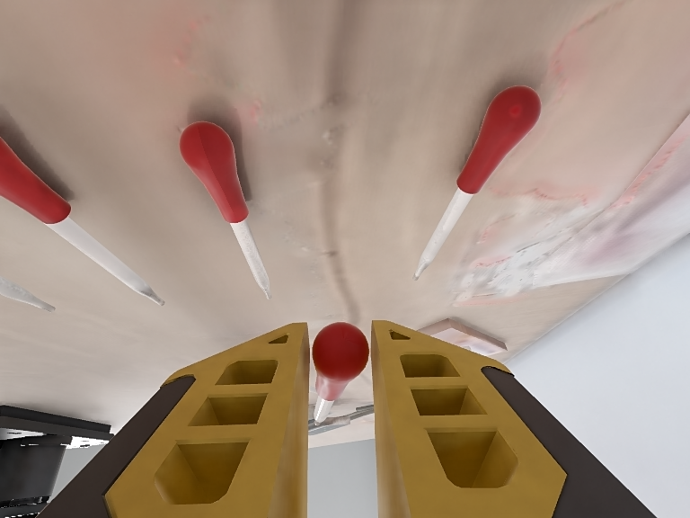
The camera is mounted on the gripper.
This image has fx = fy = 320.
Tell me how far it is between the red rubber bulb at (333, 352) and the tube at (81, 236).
approx 11.4 cm

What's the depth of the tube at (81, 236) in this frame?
12.4 cm, roughly.

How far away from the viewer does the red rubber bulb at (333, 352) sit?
It's roughly 7.9 cm from the lens.

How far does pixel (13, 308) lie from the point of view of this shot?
Its depth is about 17.3 cm.

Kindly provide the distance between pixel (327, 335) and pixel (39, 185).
It's about 10.7 cm.

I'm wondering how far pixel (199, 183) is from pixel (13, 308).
Approximately 14.9 cm.

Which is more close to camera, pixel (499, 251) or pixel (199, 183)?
That's pixel (199, 183).

